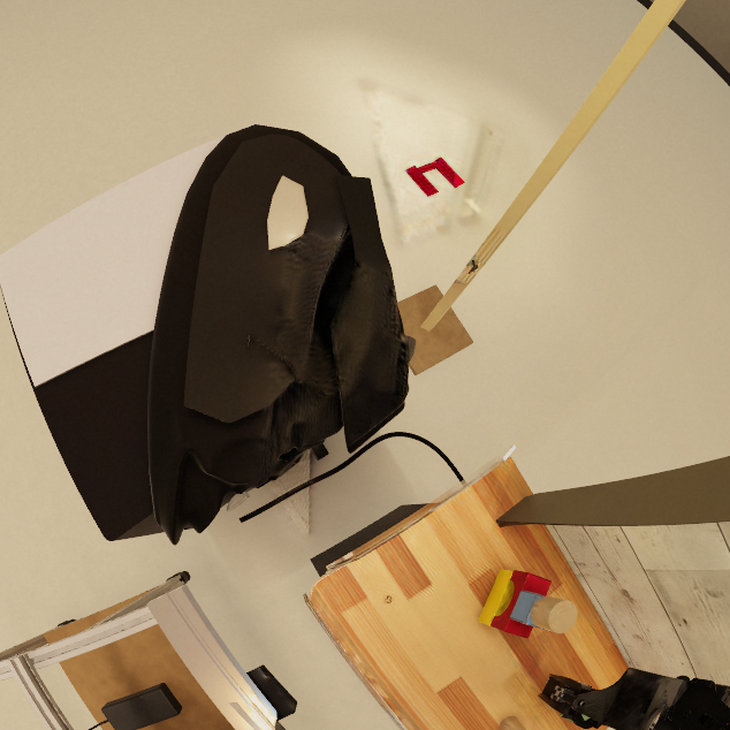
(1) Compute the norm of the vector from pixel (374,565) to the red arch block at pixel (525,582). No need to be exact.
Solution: 14 centimeters
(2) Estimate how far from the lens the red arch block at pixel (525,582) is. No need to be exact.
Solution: 36 centimeters
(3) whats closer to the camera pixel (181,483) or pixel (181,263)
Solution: pixel (181,483)
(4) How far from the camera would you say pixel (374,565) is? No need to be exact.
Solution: 40 centimeters
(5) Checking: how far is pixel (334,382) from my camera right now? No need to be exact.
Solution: 44 centimeters
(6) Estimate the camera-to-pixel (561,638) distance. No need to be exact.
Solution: 40 centimeters
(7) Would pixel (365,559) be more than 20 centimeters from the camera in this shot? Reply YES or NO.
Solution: YES
